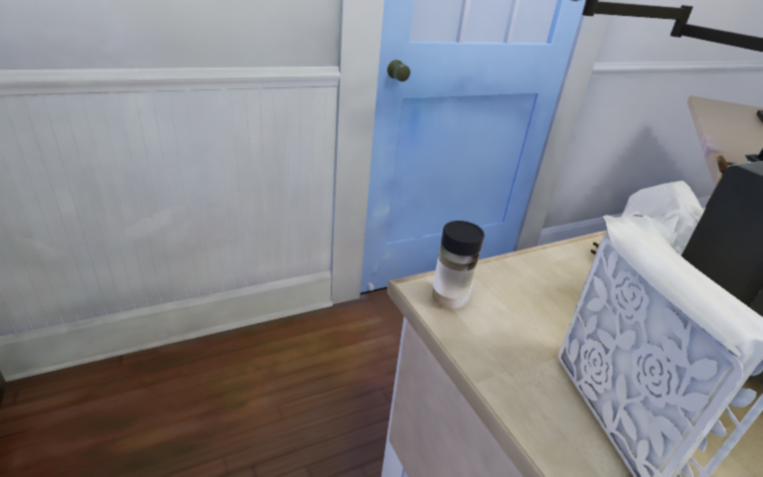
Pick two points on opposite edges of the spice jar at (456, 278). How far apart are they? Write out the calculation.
Actual span: about 4.4 cm
Opposite edges: (435, 274), (472, 282)
Span in pixels = sqrt((472 - 435)^2 + (282 - 274)^2) = 38 px
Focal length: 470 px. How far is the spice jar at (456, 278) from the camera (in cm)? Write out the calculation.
Depth = focal length * actual span / span in pixels = 470 * 4.4 / 38 = 54.4 cm
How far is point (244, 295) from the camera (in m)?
1.697
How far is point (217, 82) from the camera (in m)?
1.287
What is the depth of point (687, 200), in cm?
74.6
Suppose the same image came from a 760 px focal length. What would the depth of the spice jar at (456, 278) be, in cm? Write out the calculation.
Depth = focal length * actual span / span in pixels = 760 * 4.4 / 38 = 88.0 cm
